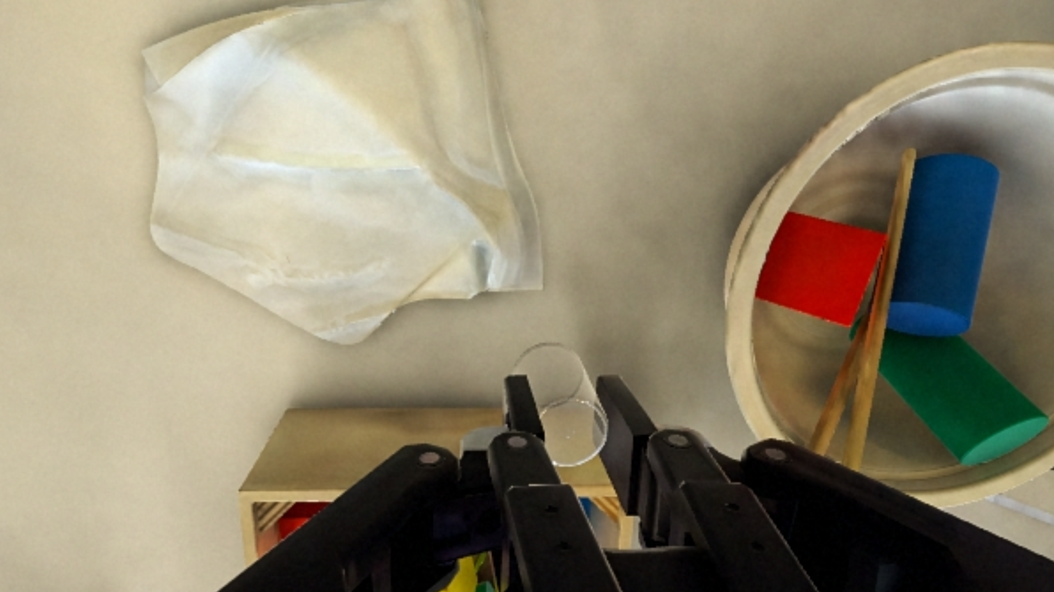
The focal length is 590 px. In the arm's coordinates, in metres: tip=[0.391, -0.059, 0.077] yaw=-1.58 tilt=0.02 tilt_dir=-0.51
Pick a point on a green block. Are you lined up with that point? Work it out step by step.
Green block: at (950, 368)
Going straight down, the gripper lands at: (527, 324)
Error right in the image: about 0.144 m
Error up in the image: about -0.002 m
Image right, in the arm's axes = (cos(yaw), sin(yaw)) = (cos(-1.58), sin(-1.58)) = (-0.009, -1.000)
Image up, in the arm's axes = (-sin(yaw), cos(yaw)) = (1.000, -0.009)
Move = error right * image right + error up * image up = 0.144 * (-0.009, -1.000) + (-0.002) * (1.000, -0.009) = (-0.003, -0.144) m
New position = tip + move = (0.391, -0.059) + (-0.003, -0.144) = (0.388, -0.203) m
Length of the move = sqrt((-0.003)^2 + (-0.144)^2) = 0.144 m
Lined up (within 0.02 m)? 0.144 >= 0.02, so no
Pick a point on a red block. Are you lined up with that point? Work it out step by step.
Red block: at (800, 260)
Going straight down, the gripper lands at: (527, 324)
Error right in the image: about 0.078 m
Error up in the image: about 0.038 m
Image right, in the arm's axes = (cos(yaw), sin(yaw)) = (cos(-1.58), sin(-1.58)) = (-0.009, -1.000)
Image up, in the arm's axes = (-sin(yaw), cos(yaw)) = (1.000, -0.009)
Move = error right * image right + error up * image up = 0.078 * (-0.009, -1.000) + 0.038 * (1.000, -0.009) = (0.037, -0.078) m
New position = tip + move = (0.391, -0.059) + (0.037, -0.078) = (0.428, -0.137) m
Length of the move = sqrt(0.037^2 + (-0.078)^2) = 0.086 m
Lined up (within 0.02 m)? 0.086 >= 0.02, so no
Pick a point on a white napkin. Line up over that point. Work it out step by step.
White napkin: at (331, 197)
Going straight down, the gripper lands at: (527, 324)
Error right in the image: about -0.075 m
Error up in the image: about 0.052 m
Image right, in the arm's axes = (cos(yaw), sin(yaw)) = (cos(-1.58), sin(-1.58)) = (-0.009, -1.000)
Image up, in the arm's axes = (-sin(yaw), cos(yaw)) = (1.000, -0.009)
Move = error right * image right + error up * image up = -0.075 * (-0.009, -1.000) + 0.052 * (1.000, -0.009) = (0.053, 0.075) m
New position = tip + move = (0.391, -0.059) + (0.053, 0.075) = (0.444, 0.016) m
Length of the move = sqrt(0.053^2 + 0.075^2) = 0.092 m
Lined up before moving (within 0.02 m)? 0.092 >= 0.02, so no
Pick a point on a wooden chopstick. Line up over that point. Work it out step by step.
Wooden chopstick: at (856, 423)
Going straight down, the gripper lands at: (527, 324)
Error right in the image: about 0.107 m
Error up in the image: about -0.018 m
Image right, in the arm's axes = (cos(yaw), sin(yaw)) = (cos(-1.58), sin(-1.58)) = (-0.009, -1.000)
Image up, in the arm's axes = (-sin(yaw), cos(yaw)) = (1.000, -0.009)
Move = error right * image right + error up * image up = 0.107 * (-0.009, -1.000) + (-0.018) * (1.000, -0.009) = (-0.019, -0.107) m
New position = tip + move = (0.391, -0.059) + (-0.019, -0.107) = (0.372, -0.166) m
Length of the move = sqrt((-0.019)^2 + (-0.107)^2) = 0.109 m
Lined up before moving (within 0.02 m)? 0.109 >= 0.02, so no
